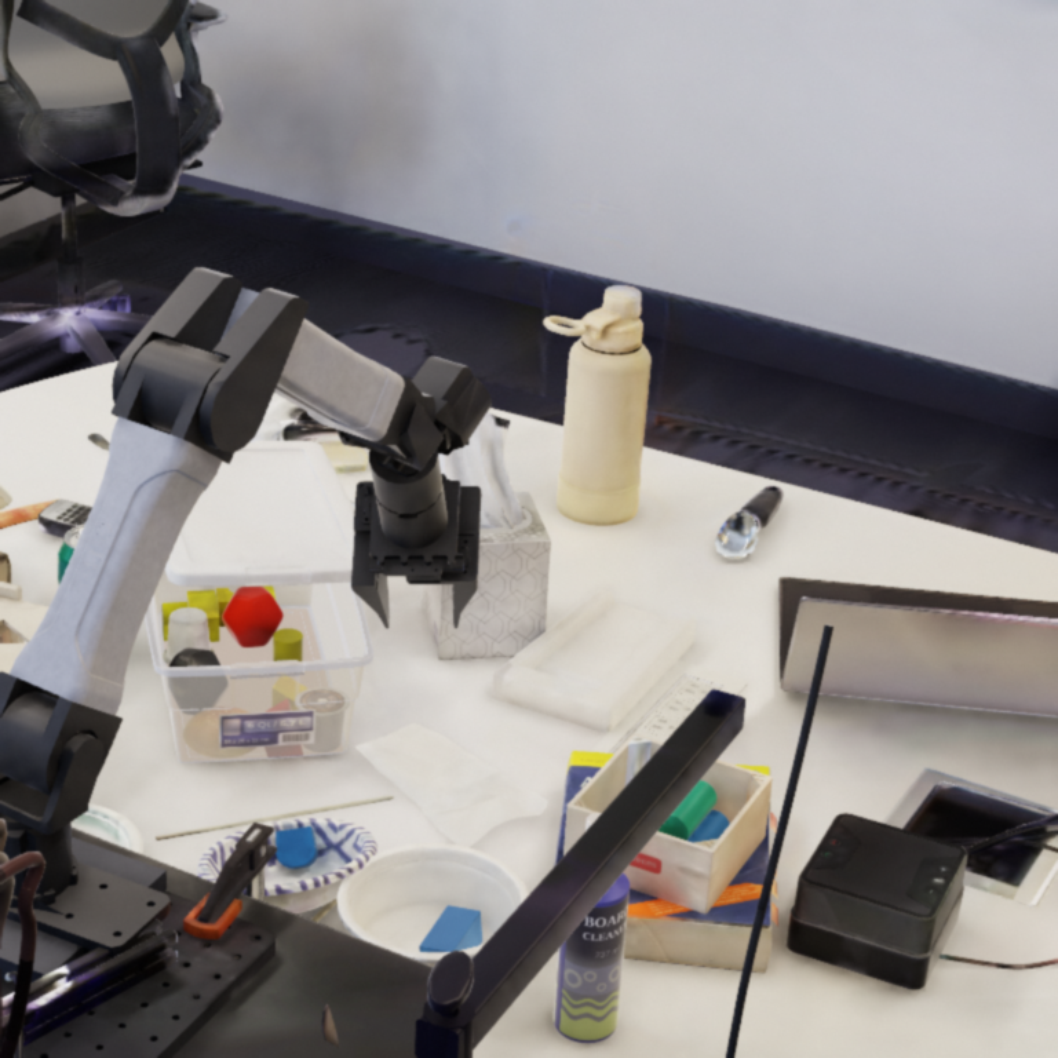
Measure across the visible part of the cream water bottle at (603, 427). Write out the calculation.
True size ≈ 24.7 cm
Edges: (595, 310), (610, 524)
Size in pixels = √((610 - 595)² + (524 - 310)²) = 215 px
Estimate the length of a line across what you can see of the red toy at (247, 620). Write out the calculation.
True size ≈ 5.6 cm
Edges: (232, 636), (272, 595)
Size in pixels = √((272 - 232)² + (636 - 595)²) = 57 px
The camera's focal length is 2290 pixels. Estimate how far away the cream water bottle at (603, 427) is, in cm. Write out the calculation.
Distance = focal length · true size / size in pixels = 2290 · 24.7 / 215 = 263.1 cm
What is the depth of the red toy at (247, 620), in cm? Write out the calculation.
Distance = focal length · true size / size in pixels = 2290 · 5.6 / 57 = 225.0 cm
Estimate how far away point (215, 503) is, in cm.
230.4
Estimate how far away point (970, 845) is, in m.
2.05
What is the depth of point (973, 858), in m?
2.04
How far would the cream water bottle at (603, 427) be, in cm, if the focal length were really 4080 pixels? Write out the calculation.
Distance = focal length · true size / size in pixels = 4080 · 24.7 / 215 = 468.7 cm
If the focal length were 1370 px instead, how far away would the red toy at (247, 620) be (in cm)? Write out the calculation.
Distance = focal length · true size / size in pixels = 1370 · 5.6 / 57 = 134.6 cm
